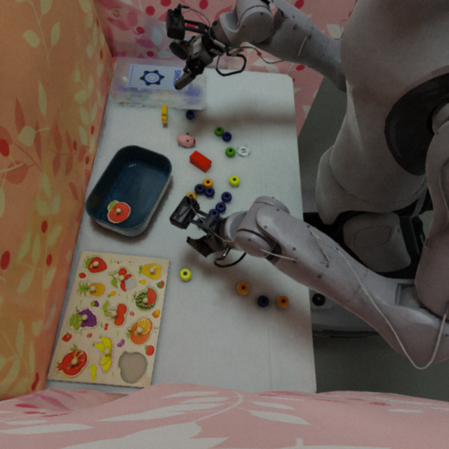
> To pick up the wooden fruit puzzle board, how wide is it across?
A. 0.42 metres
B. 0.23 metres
B.
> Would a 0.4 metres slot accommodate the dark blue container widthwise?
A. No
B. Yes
B.
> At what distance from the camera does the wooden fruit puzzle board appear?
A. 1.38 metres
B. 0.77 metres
B.
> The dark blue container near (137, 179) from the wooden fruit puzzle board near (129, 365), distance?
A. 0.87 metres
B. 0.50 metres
B.
